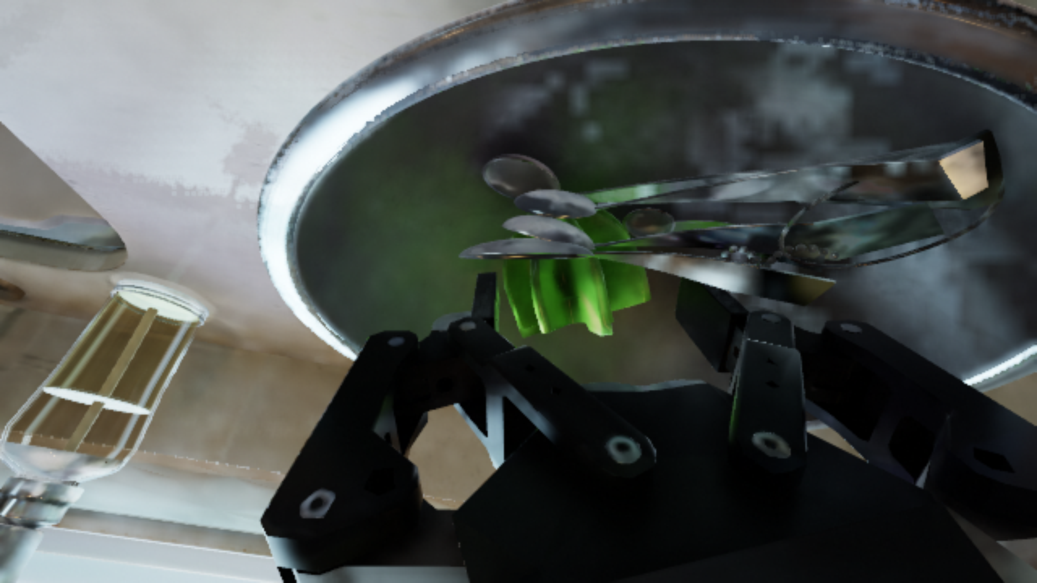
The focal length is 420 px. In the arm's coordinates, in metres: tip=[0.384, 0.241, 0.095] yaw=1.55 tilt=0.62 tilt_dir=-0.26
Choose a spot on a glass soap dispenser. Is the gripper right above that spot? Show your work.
Glass soap dispenser: pixel (72, 449)
Spot straight below the gripper: (586, 237)
Error right in the image ≈ -0.290 m
Error up in the image ≈ -0.134 m
Image right, in the arm's axes = (cos(yaw), sin(yaw)) = (cos(1.55), sin(1.55)) = (0.021, 1.000)
Image up, in the arm's axes = (-sin(yaw), cos(yaw)) = (-1.000, 0.021)
Move = error right · image right + error up · image up = -0.290 · (0.021, 1.000) + (-0.134) · (-1.000, 0.021) = (0.128, -0.293) m
Target = tip + move = (0.384, 0.241) + (0.128, -0.293) = (0.512, -0.052) m
Length of the move = √(0.128² + (-0.293)²) = 0.320 m
Lined up (within 0.02 m)? 0.320 ≥ 0.02, so no
